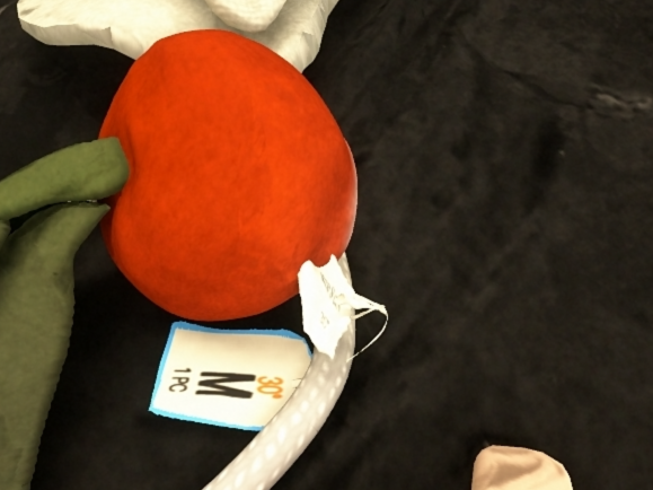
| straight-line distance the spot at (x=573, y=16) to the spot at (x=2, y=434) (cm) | 27.9 |
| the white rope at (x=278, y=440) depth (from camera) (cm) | 17.4 |
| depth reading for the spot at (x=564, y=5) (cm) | 27.4 |
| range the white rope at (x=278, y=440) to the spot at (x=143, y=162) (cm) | 8.6 |
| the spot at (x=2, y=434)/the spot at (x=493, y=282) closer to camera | spot at (x=2, y=434) |
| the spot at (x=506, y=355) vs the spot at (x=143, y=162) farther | spot at (x=506, y=355) |
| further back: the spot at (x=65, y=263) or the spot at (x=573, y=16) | spot at (x=573, y=16) |
